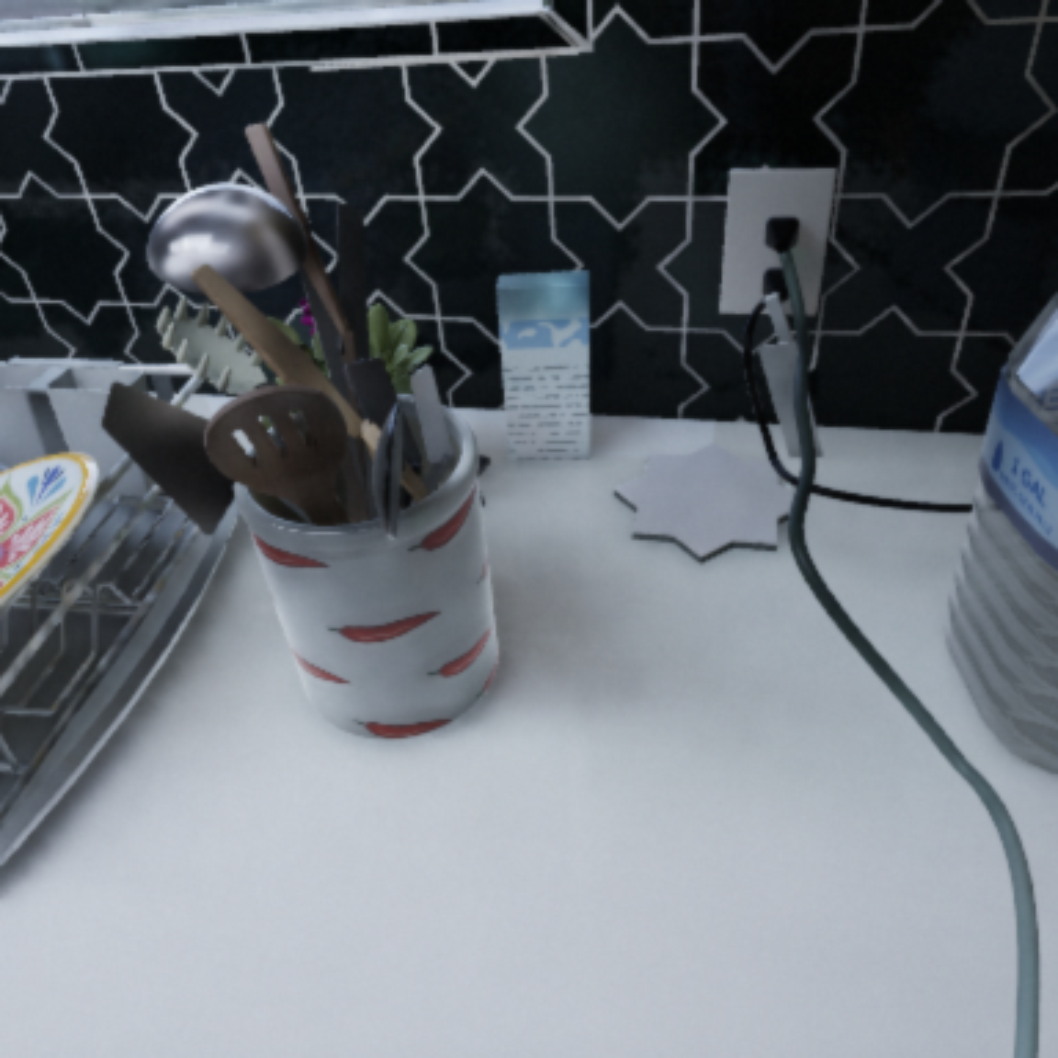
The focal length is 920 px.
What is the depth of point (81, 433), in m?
0.723
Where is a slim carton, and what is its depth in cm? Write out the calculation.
Pixel: (552, 392)
Edge pixels: (502, 365), (589, 365)
Size in the image = 589 − 502 = 87 px
Real size ≈ 7.0 cm
Distance from the camera = focal length × real size / size in the image = 920 × 7.0 / 87 = 74.0 cm
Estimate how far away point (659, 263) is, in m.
0.742
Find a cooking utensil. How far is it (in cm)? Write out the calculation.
Pixel: (172, 461)
Edge pixels: (115, 383), (231, 502)
Size in the image = √((231 − 115)² + (502 − 383)²) = 166 px
Real size ≈ 8.8 cm
Distance from the camera = focal length × real size / size in the image = 920 × 8.8 / 166 = 48.8 cm
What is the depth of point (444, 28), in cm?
67.2
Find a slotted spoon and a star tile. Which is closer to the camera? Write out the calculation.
Slotted spoon: pixel (307, 455), depth ≈ 44.3 cm
Star tile: pixel (748, 494), depth ≈ 72.0 cm
Depths: 44.3 < 72.0
Closer to the camera: slotted spoon
